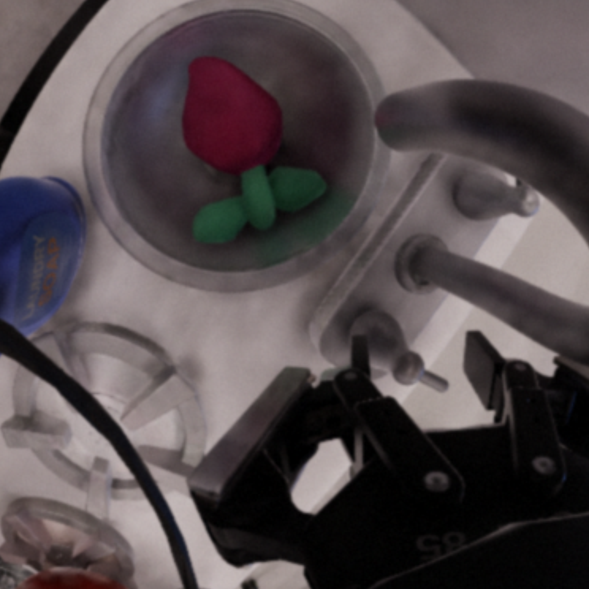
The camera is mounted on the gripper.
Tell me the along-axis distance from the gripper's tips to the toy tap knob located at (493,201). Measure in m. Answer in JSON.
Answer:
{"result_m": 0.022}
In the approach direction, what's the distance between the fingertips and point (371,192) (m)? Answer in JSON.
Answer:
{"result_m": 0.049}
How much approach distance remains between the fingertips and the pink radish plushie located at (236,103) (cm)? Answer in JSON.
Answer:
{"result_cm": 3.3}
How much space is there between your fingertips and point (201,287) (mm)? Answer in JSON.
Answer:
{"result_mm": 114}
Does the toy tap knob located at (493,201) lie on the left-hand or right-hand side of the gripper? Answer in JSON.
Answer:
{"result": "right"}
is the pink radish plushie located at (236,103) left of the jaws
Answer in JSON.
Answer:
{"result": true}
